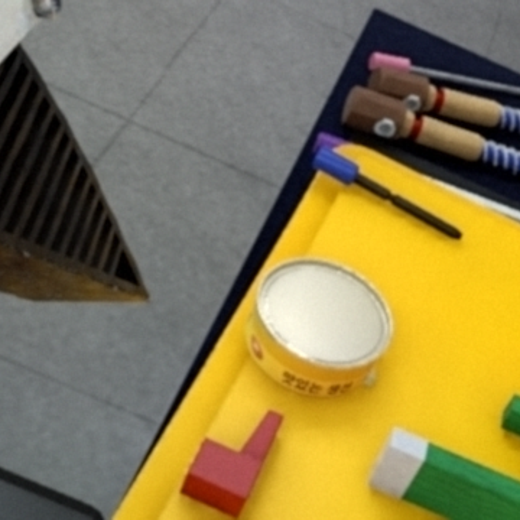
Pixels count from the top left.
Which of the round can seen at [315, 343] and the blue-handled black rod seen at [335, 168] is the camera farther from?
blue-handled black rod
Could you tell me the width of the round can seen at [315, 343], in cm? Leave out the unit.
7.2
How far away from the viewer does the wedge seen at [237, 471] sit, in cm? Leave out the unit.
50.1
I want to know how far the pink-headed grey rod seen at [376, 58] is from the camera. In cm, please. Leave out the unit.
100.9
